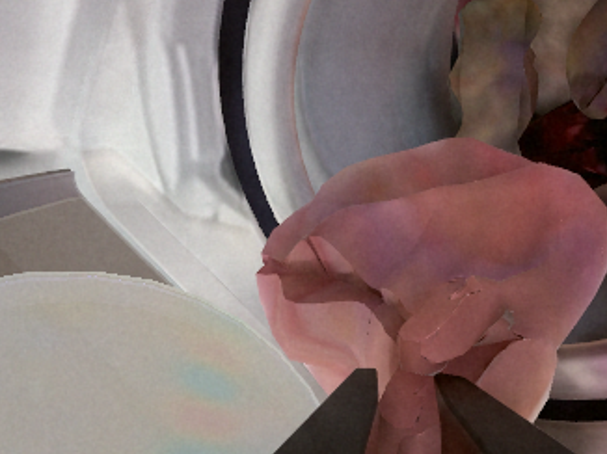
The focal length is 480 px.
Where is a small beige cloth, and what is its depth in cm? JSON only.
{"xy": [488, 79], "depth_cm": 34.4}
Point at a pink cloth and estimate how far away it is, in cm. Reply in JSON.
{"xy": [380, 233], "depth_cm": 12.3}
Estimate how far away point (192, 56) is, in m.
0.182
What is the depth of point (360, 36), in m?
0.265
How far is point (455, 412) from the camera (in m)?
0.068
